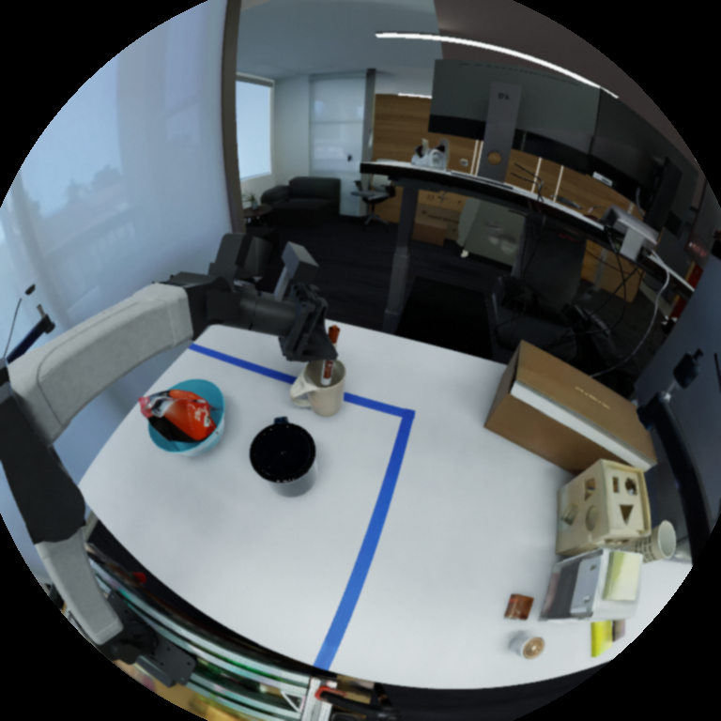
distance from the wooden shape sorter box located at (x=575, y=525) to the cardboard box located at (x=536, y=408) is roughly 24 centimetres
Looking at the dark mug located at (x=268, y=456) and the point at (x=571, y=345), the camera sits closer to the dark mug located at (x=268, y=456).
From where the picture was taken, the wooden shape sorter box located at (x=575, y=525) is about 31 centimetres away.
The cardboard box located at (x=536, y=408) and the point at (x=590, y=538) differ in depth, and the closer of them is the point at (x=590, y=538).
